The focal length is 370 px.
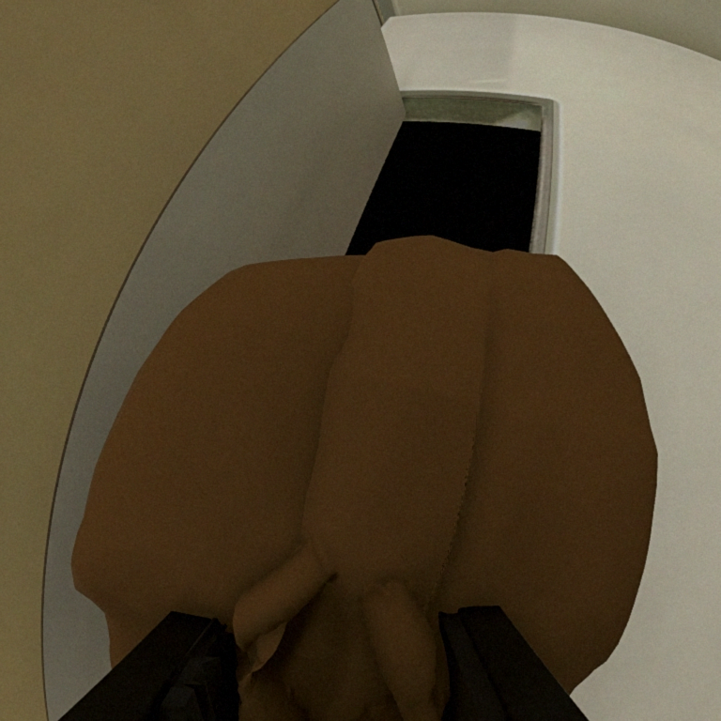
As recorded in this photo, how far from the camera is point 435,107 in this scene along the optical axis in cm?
23.1

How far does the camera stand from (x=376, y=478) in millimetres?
54

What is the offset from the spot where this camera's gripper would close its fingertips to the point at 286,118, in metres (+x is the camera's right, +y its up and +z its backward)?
(-0.028, 0.161, -0.064)

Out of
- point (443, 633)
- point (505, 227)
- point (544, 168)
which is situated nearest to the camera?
point (443, 633)

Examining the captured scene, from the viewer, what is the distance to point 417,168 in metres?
0.309

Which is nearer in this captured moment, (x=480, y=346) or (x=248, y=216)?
(x=480, y=346)

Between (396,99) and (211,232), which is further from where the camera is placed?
(396,99)

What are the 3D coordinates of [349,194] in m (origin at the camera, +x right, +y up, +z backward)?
(-0.006, 0.097, -0.200)

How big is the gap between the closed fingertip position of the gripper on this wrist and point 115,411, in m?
0.089

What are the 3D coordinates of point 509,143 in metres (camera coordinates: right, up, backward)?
(0.118, 0.173, -0.239)

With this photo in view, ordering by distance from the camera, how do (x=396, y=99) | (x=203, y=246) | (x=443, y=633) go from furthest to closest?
(x=396, y=99), (x=203, y=246), (x=443, y=633)

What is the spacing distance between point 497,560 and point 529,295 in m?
0.054

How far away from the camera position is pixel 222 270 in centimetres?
12.8

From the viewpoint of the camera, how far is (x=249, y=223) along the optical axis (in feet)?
0.439

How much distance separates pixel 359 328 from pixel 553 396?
0.127 feet

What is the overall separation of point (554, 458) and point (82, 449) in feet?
0.402

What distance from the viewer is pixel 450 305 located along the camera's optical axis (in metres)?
0.070

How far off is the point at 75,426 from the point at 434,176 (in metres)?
0.336

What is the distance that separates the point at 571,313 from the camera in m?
0.070

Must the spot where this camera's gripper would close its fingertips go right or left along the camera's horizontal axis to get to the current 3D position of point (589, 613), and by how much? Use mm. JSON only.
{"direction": "right", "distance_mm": 44}

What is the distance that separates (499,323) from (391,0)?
1.546ft

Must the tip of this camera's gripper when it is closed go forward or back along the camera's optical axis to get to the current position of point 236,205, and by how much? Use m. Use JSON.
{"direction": "forward", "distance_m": 0.057}

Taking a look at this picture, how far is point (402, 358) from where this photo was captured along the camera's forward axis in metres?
0.062

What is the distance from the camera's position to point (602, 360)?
0.216 ft

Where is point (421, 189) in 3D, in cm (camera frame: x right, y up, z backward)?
(5.7, 16.1, -31.5)

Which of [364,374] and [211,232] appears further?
[211,232]

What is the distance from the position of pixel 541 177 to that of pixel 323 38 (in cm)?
14.1
